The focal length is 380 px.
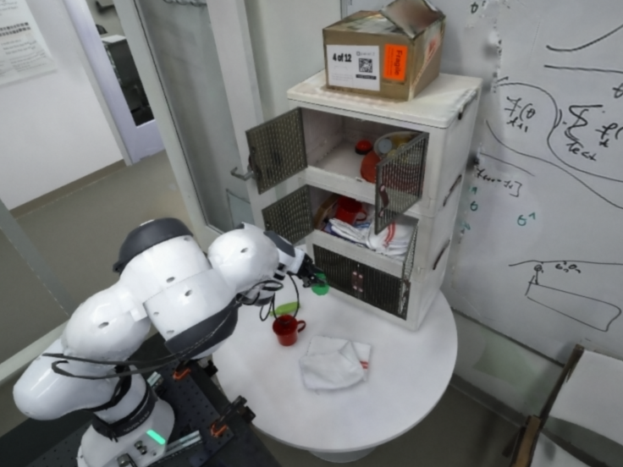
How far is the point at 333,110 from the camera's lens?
3.391ft

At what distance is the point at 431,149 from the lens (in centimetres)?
93.5

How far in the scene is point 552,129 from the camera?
1034 mm

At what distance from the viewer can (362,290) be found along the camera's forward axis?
142.9 centimetres

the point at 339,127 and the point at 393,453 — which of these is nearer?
the point at 339,127

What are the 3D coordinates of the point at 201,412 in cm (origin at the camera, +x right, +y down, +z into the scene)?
(-28.7, 46.8, 101.1)

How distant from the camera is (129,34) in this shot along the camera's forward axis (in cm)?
193.3

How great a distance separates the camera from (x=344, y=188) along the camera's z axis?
1.181 metres

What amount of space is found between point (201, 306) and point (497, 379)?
1.675m

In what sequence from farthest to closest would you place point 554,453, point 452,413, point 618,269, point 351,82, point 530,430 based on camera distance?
point 452,413, point 554,453, point 530,430, point 618,269, point 351,82

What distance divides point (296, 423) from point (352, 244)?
59.8 centimetres

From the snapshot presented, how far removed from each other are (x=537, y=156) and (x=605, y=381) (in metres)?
0.808

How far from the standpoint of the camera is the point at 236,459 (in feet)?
3.046

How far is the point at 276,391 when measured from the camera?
1.282m

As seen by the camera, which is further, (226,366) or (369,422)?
(226,366)

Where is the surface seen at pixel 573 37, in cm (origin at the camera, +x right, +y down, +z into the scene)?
(61.9, -46.3, 89.7)

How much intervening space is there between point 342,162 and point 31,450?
1190 millimetres
